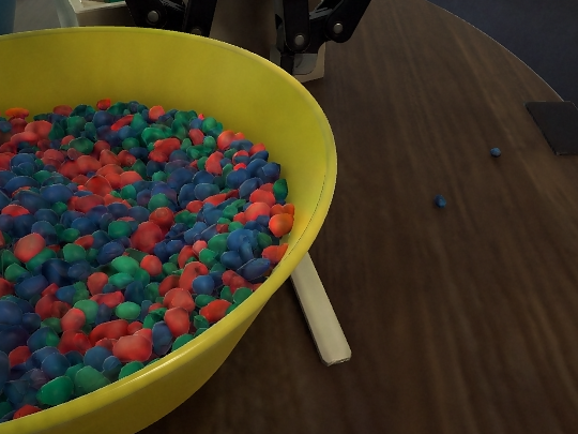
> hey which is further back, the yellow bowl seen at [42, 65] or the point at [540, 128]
point at [540, 128]
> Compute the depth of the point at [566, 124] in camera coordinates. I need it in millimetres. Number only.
284
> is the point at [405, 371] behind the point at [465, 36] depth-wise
No
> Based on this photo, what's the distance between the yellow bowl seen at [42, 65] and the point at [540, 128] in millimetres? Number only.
242
